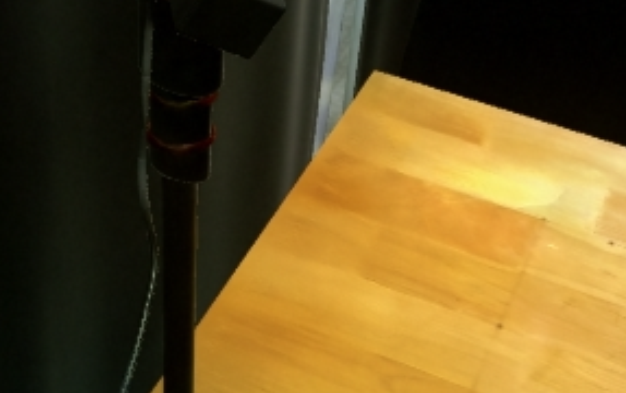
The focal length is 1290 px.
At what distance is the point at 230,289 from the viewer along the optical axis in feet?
3.702

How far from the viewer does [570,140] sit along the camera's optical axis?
4.339 ft

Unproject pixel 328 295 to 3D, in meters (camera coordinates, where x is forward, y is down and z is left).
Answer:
(1.132, 0.087, -0.013)

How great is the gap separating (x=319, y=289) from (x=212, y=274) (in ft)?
0.554

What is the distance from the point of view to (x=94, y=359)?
41.25 inches

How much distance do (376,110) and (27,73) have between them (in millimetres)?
615

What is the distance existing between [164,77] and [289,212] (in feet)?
1.703

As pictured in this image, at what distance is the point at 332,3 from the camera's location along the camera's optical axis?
1.740m

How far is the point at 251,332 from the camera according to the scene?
3.585 ft

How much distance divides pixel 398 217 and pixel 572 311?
183 millimetres

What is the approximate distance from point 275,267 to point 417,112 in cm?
27.7

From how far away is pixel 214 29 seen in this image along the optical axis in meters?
0.588

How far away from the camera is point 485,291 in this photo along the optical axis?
1.152 metres

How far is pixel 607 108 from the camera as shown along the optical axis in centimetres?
163.4

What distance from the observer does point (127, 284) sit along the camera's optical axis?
41.74 inches

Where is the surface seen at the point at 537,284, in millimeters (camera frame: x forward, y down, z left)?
(1164, 78, -200)

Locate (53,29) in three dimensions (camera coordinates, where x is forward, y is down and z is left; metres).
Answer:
(0.787, -0.103, 0.160)
